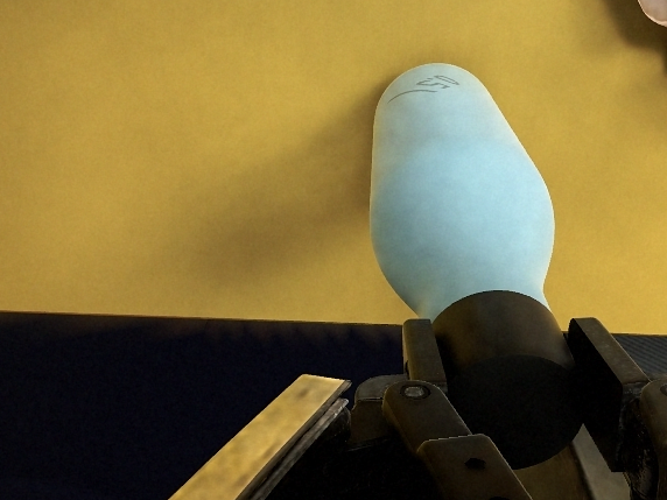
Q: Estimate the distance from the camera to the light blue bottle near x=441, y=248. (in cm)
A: 19.4
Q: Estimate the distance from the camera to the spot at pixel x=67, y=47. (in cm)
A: 38.4
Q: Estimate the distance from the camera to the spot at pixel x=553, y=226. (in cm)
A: 22.5
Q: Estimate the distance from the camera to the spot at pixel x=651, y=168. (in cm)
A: 40.0
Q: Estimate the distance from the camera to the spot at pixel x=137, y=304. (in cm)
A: 46.3
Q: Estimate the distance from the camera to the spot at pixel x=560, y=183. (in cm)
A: 40.7
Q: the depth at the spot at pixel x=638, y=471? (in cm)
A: 12.3
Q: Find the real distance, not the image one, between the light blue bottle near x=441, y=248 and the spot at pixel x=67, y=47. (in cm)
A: 29.0
